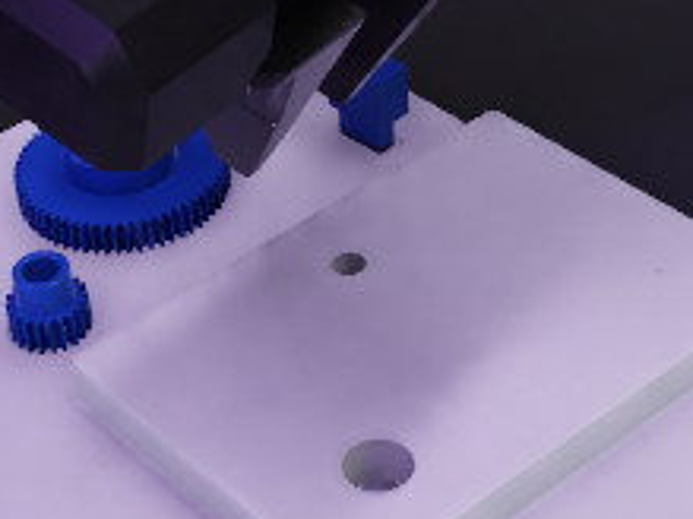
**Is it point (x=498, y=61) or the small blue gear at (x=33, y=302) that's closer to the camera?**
small blue gear at (x=33, y=302)

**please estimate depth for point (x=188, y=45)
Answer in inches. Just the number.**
12.9

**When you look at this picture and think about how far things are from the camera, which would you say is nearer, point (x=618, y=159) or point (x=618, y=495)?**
point (x=618, y=495)

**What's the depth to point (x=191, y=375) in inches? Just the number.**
18.8

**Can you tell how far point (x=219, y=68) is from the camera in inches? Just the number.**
13.3

